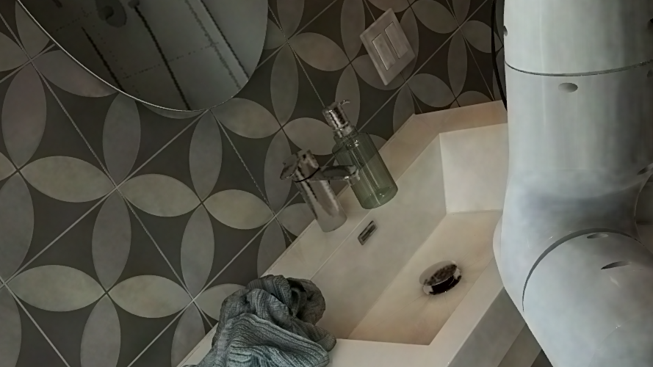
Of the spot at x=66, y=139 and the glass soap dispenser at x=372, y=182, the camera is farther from the glass soap dispenser at x=372, y=182.
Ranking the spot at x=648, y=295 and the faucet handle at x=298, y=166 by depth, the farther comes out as the faucet handle at x=298, y=166.
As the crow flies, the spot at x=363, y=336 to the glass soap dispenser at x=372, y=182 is 0.9 feet.
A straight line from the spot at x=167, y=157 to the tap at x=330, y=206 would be 1.0 feet long.
